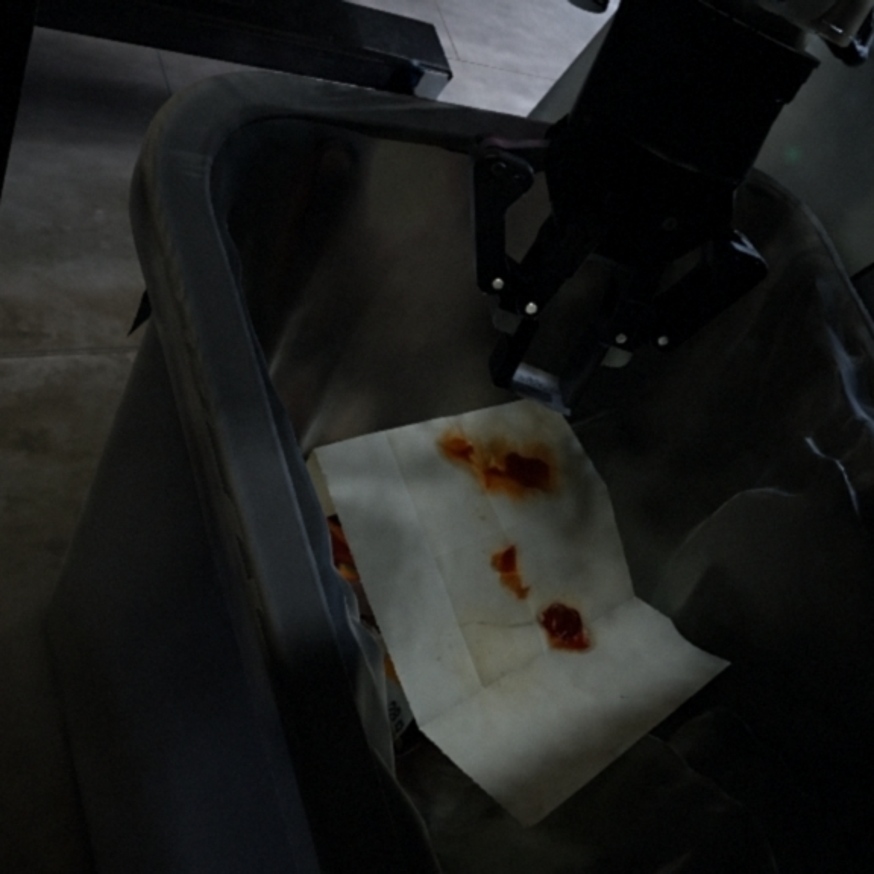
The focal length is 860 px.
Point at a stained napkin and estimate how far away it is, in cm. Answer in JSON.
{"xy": [487, 572], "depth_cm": 45.3}
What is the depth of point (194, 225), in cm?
26.7
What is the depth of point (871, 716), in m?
0.45
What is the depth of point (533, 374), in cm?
41.3
